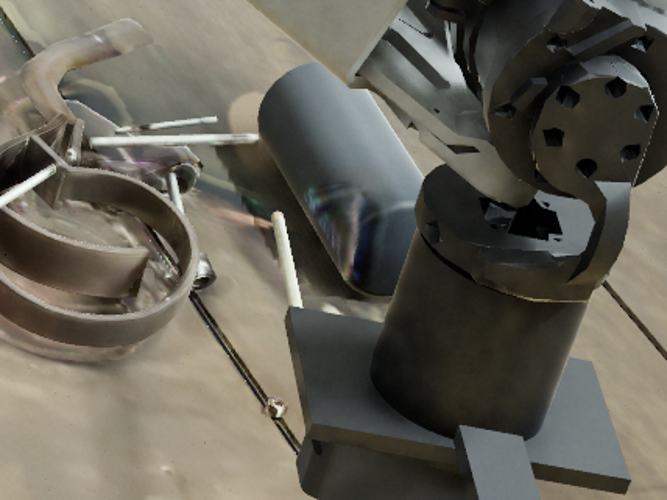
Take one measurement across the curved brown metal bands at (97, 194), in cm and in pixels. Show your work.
True size ≈ 9.7 cm
Edges: (28, 132), (202, 289)
Size in pixels = √((202 - 28)² + (289 - 132)²) = 234 px
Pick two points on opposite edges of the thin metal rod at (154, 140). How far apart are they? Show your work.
True size ≈ 7.2 cm
Edges: (90, 142), (258, 138)
Size in pixels = √((258 - 90)² + (142 - 138)²) = 168 px
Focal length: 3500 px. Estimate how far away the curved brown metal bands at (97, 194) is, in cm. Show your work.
Distance = focal length · true size / size in pixels = 3500 · 9.7 / 234 = 145.1 cm
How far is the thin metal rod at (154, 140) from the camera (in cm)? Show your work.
Distance = focal length · true size / size in pixels = 3500 · 7.2 / 168 = 150.0 cm
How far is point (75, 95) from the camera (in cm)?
158.6
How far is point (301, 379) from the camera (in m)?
1.07
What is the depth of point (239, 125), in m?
1.60
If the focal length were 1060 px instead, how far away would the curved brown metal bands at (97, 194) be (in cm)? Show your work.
Distance = focal length · true size / size in pixels = 1060 · 9.7 / 234 = 43.9 cm
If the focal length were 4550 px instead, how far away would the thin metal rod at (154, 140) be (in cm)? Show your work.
Distance = focal length · true size / size in pixels = 4550 · 7.2 / 168 = 195.0 cm
